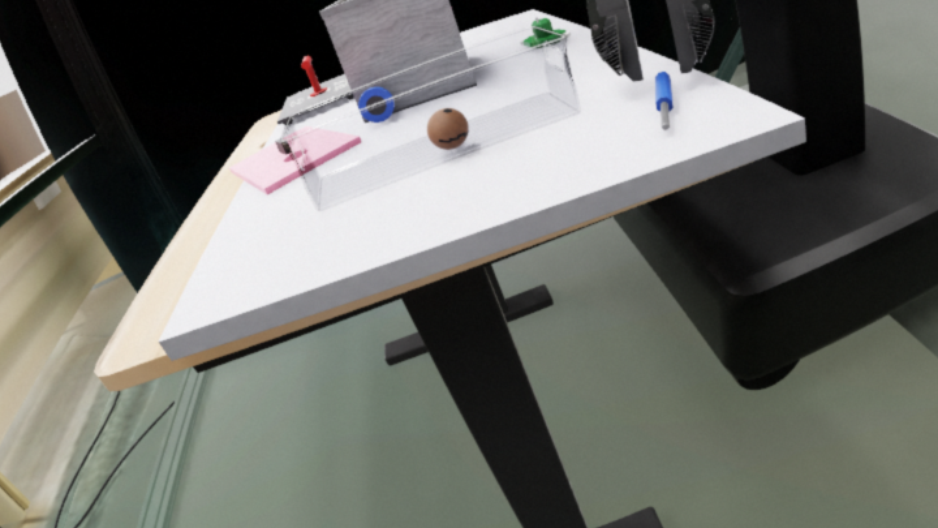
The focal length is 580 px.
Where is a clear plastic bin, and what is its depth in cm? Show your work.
Position in the image: (384, 153)
Opposite edges: (296, 165), (569, 62)
Span in pixels = sqrt((569 - 296)^2 + (165 - 62)^2) = 292 px
Physical span ≈ 24.3 cm
Distance from the camera = focal length * physical span / span in pixels = 580 * 24.3 / 292 = 48.3 cm
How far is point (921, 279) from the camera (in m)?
0.70
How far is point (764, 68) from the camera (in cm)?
83.6
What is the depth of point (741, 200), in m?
0.85
